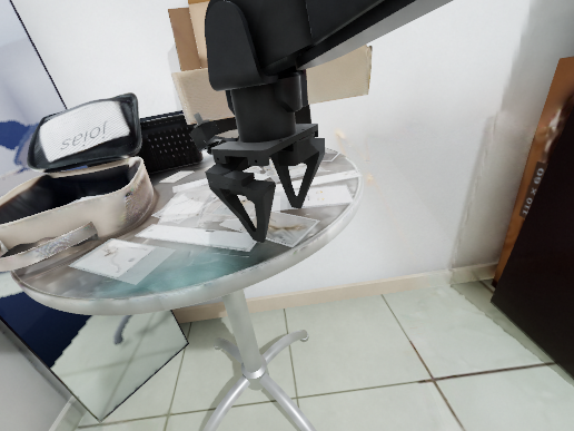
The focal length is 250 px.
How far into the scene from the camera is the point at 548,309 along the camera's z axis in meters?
0.888

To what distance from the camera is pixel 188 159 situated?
1.972 feet

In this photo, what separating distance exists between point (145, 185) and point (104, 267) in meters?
0.166

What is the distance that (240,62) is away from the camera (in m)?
0.189

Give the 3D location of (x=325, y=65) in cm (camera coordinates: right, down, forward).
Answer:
(5.8, -24.3, 42.1)

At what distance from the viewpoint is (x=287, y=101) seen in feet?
0.698

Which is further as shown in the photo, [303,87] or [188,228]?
[188,228]

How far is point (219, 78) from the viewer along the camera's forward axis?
205 millimetres

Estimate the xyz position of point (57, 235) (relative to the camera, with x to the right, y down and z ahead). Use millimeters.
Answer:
(-300, 26, 299)

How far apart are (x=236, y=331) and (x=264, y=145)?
1.977 feet

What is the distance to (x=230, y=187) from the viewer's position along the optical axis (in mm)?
220

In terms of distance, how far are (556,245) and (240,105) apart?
3.521 feet

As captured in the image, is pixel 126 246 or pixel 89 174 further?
pixel 89 174

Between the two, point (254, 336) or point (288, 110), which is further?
point (254, 336)

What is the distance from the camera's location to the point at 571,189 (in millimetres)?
785

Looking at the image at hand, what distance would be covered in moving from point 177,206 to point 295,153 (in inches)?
9.18

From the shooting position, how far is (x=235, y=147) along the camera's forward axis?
221 mm

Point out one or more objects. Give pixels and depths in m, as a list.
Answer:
- white necklace card (112, 262): 0.276 m
- container (41, 201): 0.433 m
- long white card (246, 240): 0.291 m
